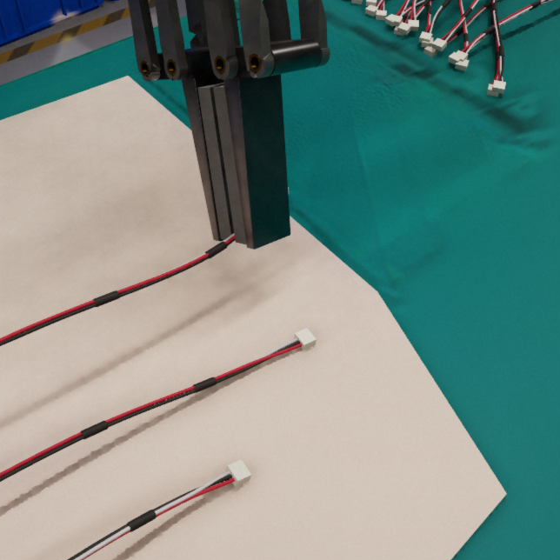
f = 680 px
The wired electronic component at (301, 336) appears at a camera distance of 0.281 m.
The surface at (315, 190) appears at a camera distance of 0.351 m.
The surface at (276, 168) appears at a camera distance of 0.265 m.
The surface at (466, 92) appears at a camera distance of 0.415 m.
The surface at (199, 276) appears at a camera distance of 0.307 m.
